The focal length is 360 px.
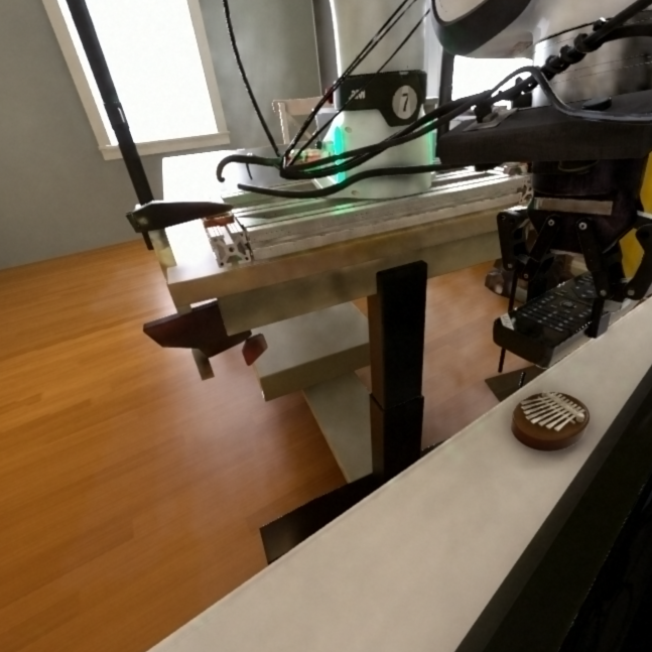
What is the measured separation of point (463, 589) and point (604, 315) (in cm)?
23.6

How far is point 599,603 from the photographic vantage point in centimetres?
14.5

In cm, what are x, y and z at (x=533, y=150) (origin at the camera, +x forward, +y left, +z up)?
(20.5, -12.4, 10.5)

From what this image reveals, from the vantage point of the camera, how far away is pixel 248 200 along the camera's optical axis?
593mm

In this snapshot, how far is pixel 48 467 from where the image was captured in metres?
1.189

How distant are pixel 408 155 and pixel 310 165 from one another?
0.826 feet

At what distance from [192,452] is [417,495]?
1039 mm

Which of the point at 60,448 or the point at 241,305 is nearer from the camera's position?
the point at 241,305

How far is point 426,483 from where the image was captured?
287mm

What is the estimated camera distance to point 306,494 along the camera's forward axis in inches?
39.16

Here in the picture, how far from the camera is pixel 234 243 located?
1.369 feet

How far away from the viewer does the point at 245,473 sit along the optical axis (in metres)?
1.076

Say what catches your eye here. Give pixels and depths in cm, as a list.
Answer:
- black remote control [540, 345]: 27.9 cm

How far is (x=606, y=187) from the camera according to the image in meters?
0.240

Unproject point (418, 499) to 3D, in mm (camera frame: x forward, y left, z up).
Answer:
(276, -71, -131)

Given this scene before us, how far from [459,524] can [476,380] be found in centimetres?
111.3

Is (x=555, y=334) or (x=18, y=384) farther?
(x=18, y=384)

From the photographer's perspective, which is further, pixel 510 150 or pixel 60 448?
pixel 60 448
